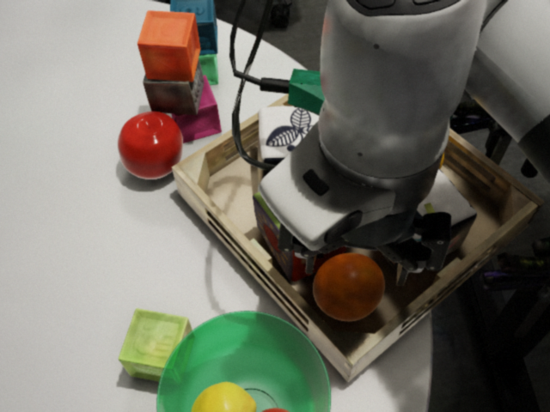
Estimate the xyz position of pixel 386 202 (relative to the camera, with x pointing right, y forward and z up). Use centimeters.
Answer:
(7.5, 41.5, 0.2)

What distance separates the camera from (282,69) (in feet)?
2.816

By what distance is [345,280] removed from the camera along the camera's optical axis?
23.62 inches

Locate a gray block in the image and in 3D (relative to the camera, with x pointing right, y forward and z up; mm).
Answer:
[172, 99], at (-121, 729, 126)

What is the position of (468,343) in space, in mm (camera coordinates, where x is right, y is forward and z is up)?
(437, 1394, -311)

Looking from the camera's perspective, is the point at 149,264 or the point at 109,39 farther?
the point at 109,39

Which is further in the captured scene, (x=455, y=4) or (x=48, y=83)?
(x=48, y=83)

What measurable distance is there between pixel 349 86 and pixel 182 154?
0.464 m

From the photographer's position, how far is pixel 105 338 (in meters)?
0.652

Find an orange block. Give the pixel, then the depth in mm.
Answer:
(168, 59), 678 mm

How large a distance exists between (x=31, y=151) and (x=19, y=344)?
260mm

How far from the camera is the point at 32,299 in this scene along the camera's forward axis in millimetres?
679

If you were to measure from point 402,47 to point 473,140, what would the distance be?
4.854 feet

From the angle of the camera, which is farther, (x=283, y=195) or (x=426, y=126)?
(x=283, y=195)

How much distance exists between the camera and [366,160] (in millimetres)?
391

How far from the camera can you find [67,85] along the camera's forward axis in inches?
33.51

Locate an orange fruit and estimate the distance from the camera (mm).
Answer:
(344, 283), 600 mm

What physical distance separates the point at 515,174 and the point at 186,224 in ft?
3.878

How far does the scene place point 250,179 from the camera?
0.751m

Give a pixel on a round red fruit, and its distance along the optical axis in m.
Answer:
(142, 155), 0.704 m

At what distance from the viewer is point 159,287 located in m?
0.683
